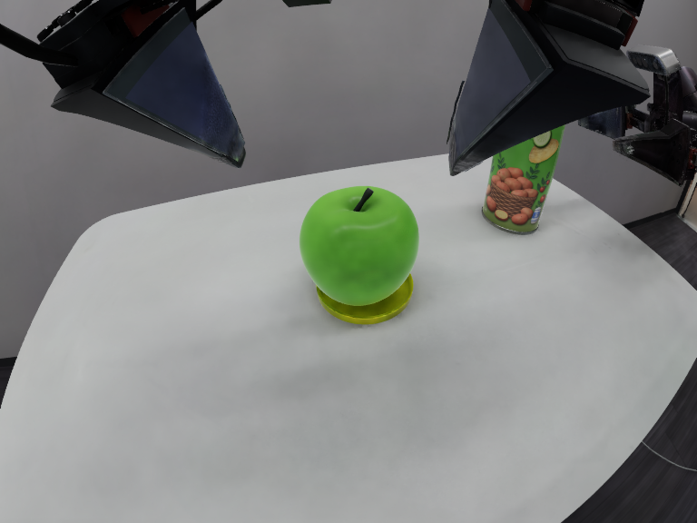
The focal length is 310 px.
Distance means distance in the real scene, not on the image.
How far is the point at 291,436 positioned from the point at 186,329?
0.115 meters

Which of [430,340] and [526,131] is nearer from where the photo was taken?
[526,131]

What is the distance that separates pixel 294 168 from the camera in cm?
73.4

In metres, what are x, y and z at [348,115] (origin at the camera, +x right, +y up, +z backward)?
(-0.001, 0.353, -0.688)

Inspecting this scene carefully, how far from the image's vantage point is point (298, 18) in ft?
1.682

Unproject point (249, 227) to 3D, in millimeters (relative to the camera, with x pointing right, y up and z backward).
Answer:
(-103, 35, -306)

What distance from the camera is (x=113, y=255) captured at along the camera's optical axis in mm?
279

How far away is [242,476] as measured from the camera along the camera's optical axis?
4.89 inches

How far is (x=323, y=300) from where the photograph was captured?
213 mm

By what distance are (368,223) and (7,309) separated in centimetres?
140.3

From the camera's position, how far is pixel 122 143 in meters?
0.552

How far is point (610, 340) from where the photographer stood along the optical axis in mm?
172

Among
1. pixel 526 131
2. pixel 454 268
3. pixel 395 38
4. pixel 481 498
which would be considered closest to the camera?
pixel 526 131

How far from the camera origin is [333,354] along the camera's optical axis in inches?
7.32

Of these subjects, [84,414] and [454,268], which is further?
[454,268]

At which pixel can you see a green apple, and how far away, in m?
[360, 257], 0.169 m

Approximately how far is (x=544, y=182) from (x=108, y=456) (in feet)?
1.327

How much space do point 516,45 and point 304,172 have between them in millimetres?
732
